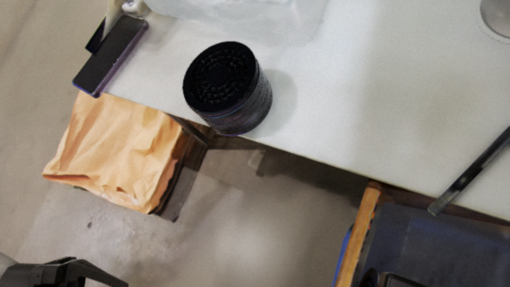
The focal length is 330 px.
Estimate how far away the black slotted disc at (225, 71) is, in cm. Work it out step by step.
True size: about 10.0 cm
Edges: (188, 103), (251, 50)
Apparent size = sqrt((251 - 188)^2 + (103 - 50)^2) = 82 px
Distance = focal length * true size / apparent size = 330 * 10.0 / 82 = 40.2 cm
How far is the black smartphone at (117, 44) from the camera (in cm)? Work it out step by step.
True size: about 16.3 cm
Edges: (83, 91), (139, 17)
Apparent size = sqrt((139 - 83)^2 + (91 - 17)^2) = 93 px
Distance = focal length * true size / apparent size = 330 * 16.3 / 93 = 57.8 cm
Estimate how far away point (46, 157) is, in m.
1.198
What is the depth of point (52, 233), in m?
1.044
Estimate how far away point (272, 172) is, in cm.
83.8
